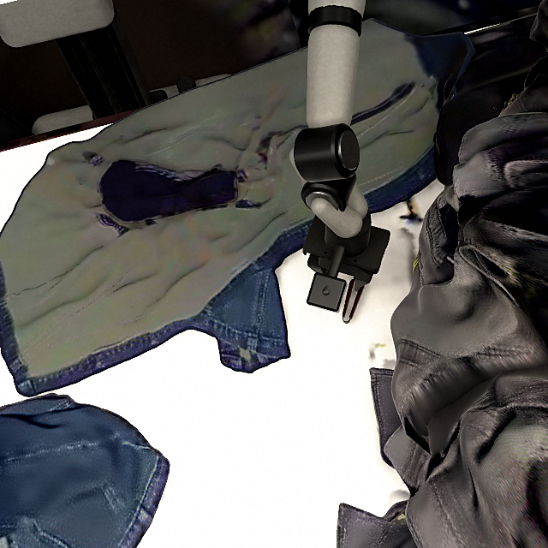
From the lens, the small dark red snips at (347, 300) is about 1.46 m away.
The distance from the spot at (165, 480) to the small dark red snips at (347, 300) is 0.35 m.
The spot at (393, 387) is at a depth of 1.27 m.
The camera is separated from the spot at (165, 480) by 1.40 m.
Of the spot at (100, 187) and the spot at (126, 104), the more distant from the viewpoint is the spot at (126, 104).
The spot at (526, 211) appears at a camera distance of 1.19 m.
